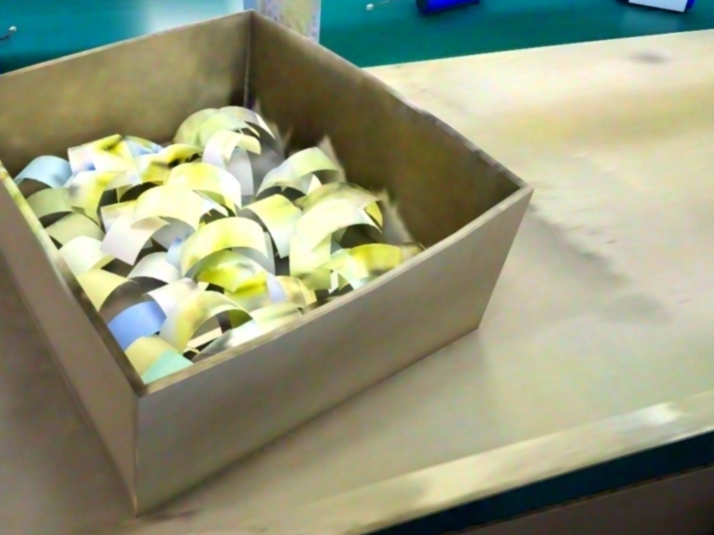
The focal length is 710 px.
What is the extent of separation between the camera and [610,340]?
32.7 cm

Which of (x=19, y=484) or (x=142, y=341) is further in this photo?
(x=142, y=341)

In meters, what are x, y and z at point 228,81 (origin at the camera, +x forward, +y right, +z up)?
(0.405, -0.074, 0.107)

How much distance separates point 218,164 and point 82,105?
3.09 inches

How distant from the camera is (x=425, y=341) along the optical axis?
0.975 ft

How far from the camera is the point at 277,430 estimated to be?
0.881 ft

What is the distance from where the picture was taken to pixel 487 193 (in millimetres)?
289

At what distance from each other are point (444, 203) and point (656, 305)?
12.1 centimetres

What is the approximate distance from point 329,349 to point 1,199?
0.149 metres

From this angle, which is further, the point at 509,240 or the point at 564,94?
the point at 564,94

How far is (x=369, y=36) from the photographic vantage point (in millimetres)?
556

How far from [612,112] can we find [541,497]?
81.4 cm

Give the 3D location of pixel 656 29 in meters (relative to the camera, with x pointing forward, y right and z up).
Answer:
(0.605, 0.255, 0.203)

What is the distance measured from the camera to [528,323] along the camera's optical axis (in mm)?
331

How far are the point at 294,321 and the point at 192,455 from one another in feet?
0.209

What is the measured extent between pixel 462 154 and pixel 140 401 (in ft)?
0.541

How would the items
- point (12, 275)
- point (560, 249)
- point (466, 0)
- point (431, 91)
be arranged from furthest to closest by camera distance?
point (466, 0) > point (431, 91) > point (560, 249) > point (12, 275)

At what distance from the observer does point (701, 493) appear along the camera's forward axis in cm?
60.0

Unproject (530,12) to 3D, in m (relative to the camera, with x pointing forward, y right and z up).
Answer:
(0.612, 0.150, 0.221)

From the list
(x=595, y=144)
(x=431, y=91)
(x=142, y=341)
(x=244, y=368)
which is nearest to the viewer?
(x=244, y=368)

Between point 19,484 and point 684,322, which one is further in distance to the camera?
point 684,322

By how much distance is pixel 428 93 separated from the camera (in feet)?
1.570

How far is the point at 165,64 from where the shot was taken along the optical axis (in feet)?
1.233
